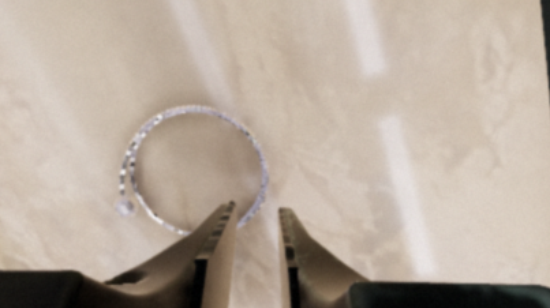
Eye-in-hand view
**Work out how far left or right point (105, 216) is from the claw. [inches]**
left 3.0 in

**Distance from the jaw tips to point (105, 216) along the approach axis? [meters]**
0.014 m

